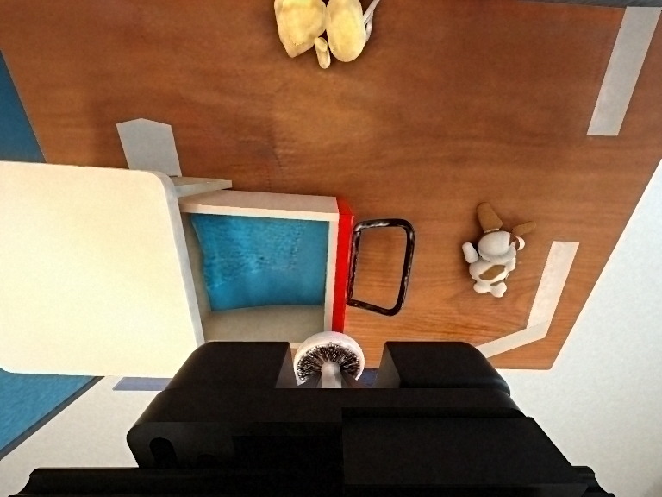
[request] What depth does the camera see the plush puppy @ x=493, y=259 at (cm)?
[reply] 21.8
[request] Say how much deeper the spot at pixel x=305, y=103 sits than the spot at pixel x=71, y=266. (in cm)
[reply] 6.0
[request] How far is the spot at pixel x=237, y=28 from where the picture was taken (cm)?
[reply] 17.4
